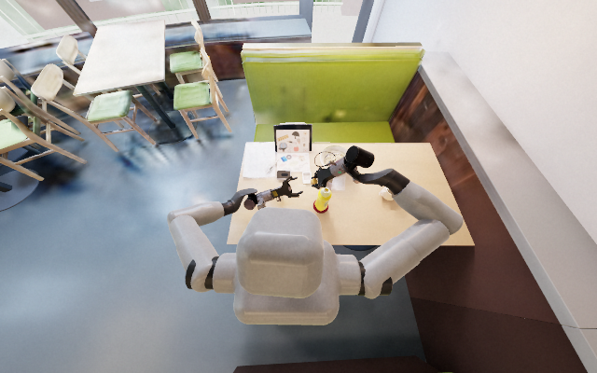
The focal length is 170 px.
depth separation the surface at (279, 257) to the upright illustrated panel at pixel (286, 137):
90.3 cm.
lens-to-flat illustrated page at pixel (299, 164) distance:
116.5 cm.
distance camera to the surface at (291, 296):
27.9 cm.
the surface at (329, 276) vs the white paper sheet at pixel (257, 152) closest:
The surface at (329, 276).
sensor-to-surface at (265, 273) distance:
26.8 cm.
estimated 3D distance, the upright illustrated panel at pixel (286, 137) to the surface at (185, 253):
87.9 cm.
